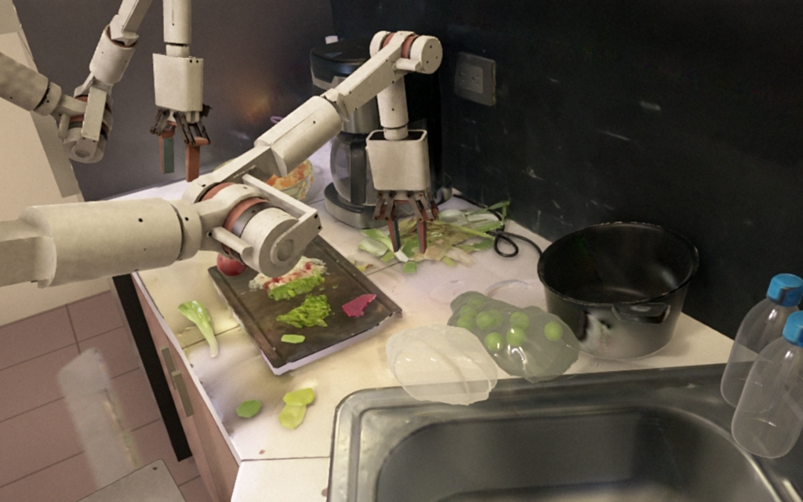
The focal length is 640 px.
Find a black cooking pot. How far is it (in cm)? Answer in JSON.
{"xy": [589, 274], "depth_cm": 96.7}
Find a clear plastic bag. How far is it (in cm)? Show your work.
Position in the image: (401, 347)
Edge pixels: (387, 357), (497, 370)
Apparent span = √((497 - 387)² + (370 - 357)²) = 111 px
Actual span ≈ 14.2 cm
Distance from the camera = focal length × actual span / apparent span = 640 × 14.2 / 111 = 81.9 cm
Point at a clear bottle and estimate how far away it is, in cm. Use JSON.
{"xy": [764, 391], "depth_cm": 65.7}
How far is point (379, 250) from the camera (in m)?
1.117
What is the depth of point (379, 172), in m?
0.965
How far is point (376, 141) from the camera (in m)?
0.937
